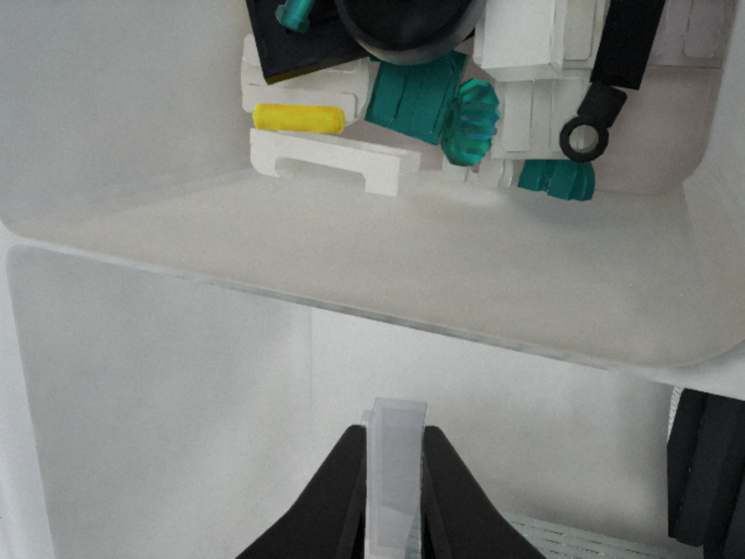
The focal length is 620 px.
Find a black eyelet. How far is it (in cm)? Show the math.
Position in the image: (601, 108)
Endpoints: (571, 160), (609, 85)
Span in pixels = sqrt((609 - 571)^2 + (160 - 85)^2) = 84 px
Actual span: about 1.3 cm
Depth = focal length * actual span / span in pixels = 620 * 1.3 / 84 = 9.6 cm
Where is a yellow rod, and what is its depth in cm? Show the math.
Position in the image: (288, 115)
Endpoints: (252, 115), (345, 120)
Span in pixels = sqrt((345 - 252)^2 + (120 - 115)^2) = 93 px
Actual span: about 1.7 cm
Depth = focal length * actual span / span in pixels = 620 * 1.7 / 93 = 11.3 cm
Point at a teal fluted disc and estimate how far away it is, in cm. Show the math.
Position in the image: (481, 115)
Endpoints: (459, 166), (481, 80)
Span in pixels = sqrt((481 - 459)^2 + (166 - 80)^2) = 89 px
Actual span: about 1.5 cm
Depth = focal length * actual span / span in pixels = 620 * 1.5 / 89 = 10.4 cm
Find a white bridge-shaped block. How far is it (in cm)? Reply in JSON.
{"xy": [384, 164], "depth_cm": 11.0}
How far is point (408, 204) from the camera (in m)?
0.106
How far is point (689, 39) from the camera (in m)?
0.099
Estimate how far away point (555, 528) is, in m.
0.141
